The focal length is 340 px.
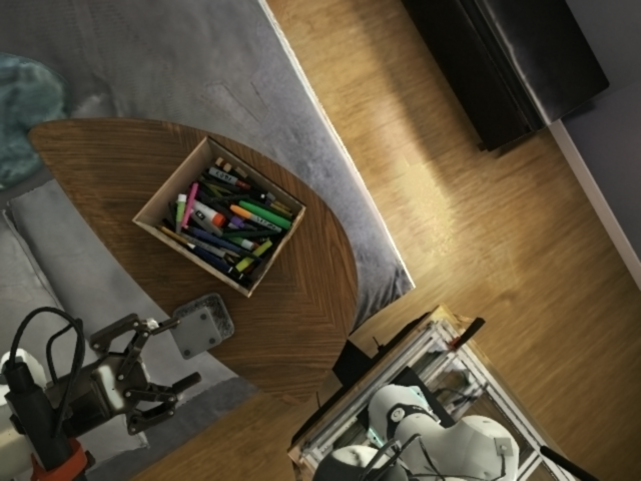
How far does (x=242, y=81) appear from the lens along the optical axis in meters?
1.246

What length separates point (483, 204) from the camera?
2001mm

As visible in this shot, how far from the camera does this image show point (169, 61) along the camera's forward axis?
119.8 centimetres

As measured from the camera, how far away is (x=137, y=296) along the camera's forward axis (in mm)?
991

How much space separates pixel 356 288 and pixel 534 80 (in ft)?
5.039

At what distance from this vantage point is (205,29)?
1.231m

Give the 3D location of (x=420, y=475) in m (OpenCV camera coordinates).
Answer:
(0.130, 0.306, 0.440)

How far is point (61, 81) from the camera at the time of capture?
3.606ft

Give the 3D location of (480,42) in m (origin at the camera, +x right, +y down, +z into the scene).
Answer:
(0.782, -0.968, 1.651)

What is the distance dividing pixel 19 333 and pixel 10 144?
1031 mm

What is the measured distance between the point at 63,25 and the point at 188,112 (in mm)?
490

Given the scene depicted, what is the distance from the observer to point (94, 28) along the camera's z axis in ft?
3.800

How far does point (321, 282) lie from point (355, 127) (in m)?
1.357

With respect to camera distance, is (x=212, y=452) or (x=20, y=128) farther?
(x=212, y=452)

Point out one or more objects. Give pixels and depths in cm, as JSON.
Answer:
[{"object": "gray bin", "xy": [203, 329], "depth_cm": 58.0}, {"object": "pen", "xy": [193, 229], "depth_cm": 62.6}, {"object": "marker", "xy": [244, 211], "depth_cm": 64.7}, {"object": "glue stick", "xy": [206, 210], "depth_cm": 65.2}]

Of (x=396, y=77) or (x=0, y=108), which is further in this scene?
(x=396, y=77)

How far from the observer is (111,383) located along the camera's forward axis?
1.398ft

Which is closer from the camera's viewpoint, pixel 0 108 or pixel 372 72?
pixel 0 108
